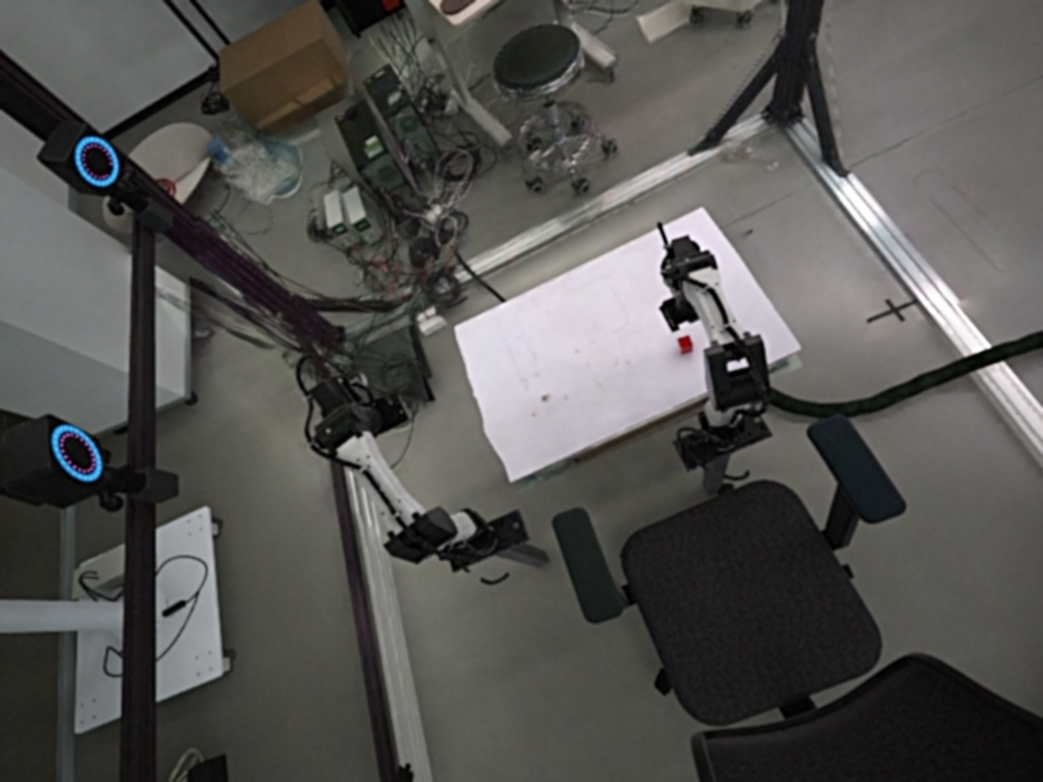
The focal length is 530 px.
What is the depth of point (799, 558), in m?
1.26
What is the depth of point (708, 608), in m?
1.27
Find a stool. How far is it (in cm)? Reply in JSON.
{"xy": [533, 57], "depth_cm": 197.7}
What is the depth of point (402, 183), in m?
2.44
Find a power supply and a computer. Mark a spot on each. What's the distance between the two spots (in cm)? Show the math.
Power supply: at (353, 202), depth: about 254.3 cm
Computer: at (368, 154), depth: about 230.3 cm
Difference across the image: about 18.8 cm
Depth difference = 254.3 - 230.3 = 24.0 cm
Total distance = sqrt(difference across the image^2 + depth difference^2) = sqrt(18.8^2 + 24.0^2) = 30.5 cm
